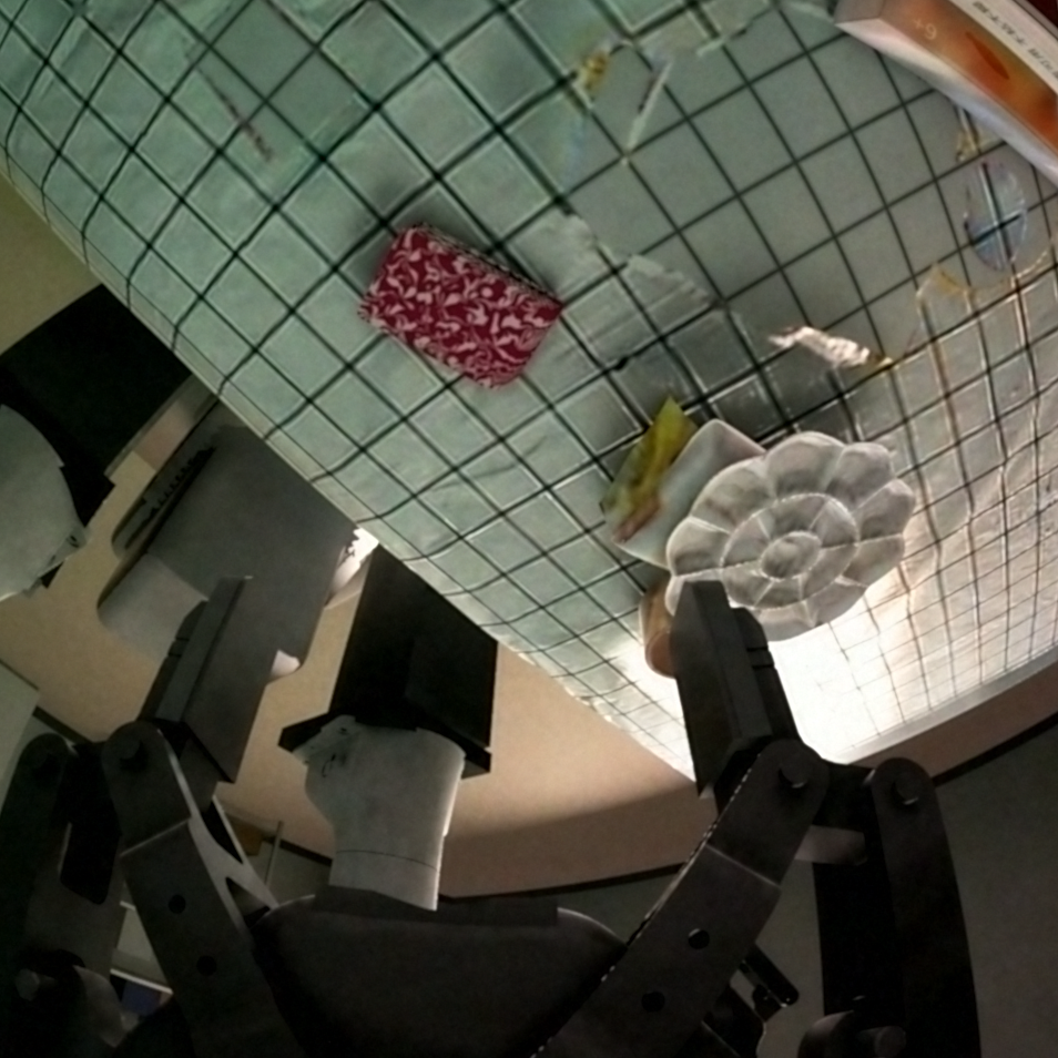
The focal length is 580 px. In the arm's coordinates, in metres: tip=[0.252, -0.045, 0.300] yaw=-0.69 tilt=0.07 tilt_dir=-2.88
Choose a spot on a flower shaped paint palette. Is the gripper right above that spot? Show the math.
Flower shaped paint palette: pixel (800, 571)
Going straight down, the gripper lands at: (516, 267)
Gap right in the picture: about 0.188 m
Gap up in the picture: about -0.168 m
Picture right, in the arm's axes = (cos(yaw), sin(yaw)) = (cos(-0.69), sin(-0.69)) = (0.771, -0.637)
Picture up, in the arm's axes = (-sin(yaw), cos(yaw)) = (0.637, 0.771)
Move = gap right * picture right + gap up * picture up = 0.188 * (0.771, -0.637) + (-0.168) * (0.637, 0.771) = (0.038, -0.249) m
Goal = tip + move = (0.252, -0.045) + (0.038, -0.249) = (0.290, -0.294) m
Distance to move = sqrt(0.038^2 + (-0.249)^2) = 0.252 m
Lined up (within 0.02 m)? 0.252 >= 0.02, so no
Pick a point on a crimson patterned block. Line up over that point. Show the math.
Crimson patterned block: pixel (413, 299)
Going straight down, the gripper lands at: (516, 267)
Gap right in the picture: about -0.053 m
Gap up in the picture: about -0.011 m
Picture right, in the arm's axes = (cos(yaw), sin(yaw)) = (cos(-0.69), sin(-0.69)) = (0.771, -0.637)
Picture up, in the arm's axes = (-sin(yaw), cos(yaw)) = (0.637, 0.771)
Move = gap right * picture right + gap up * picture up = -0.053 * (0.771, -0.637) + (-0.011) * (0.637, 0.771) = (-0.048, 0.025) m
Goal = tip + move = (0.252, -0.045) + (-0.048, 0.025) = (0.204, -0.020) m
Distance to move = sqrt((-0.048)^2 + 0.025^2) = 0.054 m
Lined up before the move (within 0.02 m)? 0.054 >= 0.02, so no
